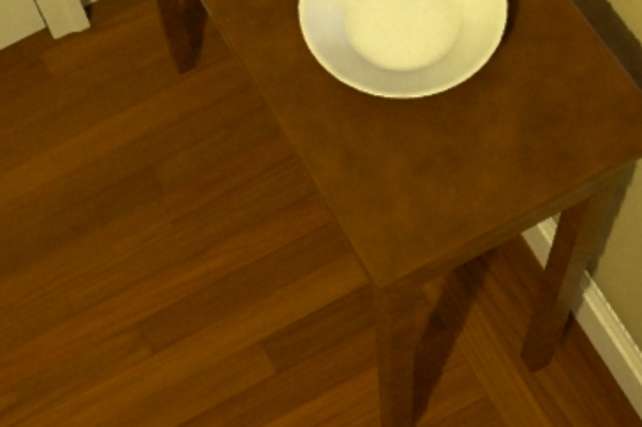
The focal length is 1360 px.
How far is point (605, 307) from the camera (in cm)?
168.4
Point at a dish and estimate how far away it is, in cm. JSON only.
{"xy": [392, 6], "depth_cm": 120.6}
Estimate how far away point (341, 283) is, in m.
1.89
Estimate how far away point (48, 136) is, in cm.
206.8
